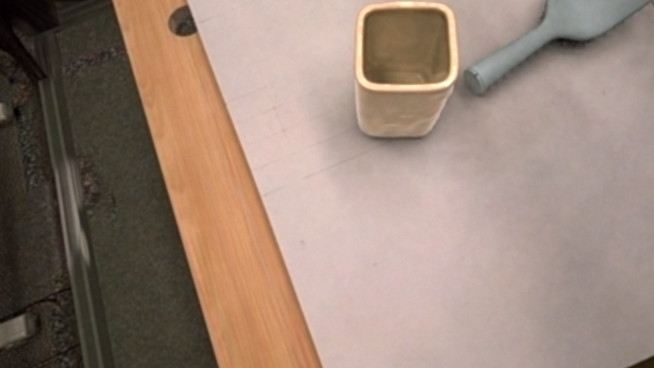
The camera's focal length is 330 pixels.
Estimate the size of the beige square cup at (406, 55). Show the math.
Actual size ~ 12.1 cm
Opposite edges: (406, 1), (406, 136)
Size in the image = 136 - 1 = 135 px
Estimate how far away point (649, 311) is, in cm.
30.1
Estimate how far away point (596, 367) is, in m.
0.292
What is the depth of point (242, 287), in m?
0.344
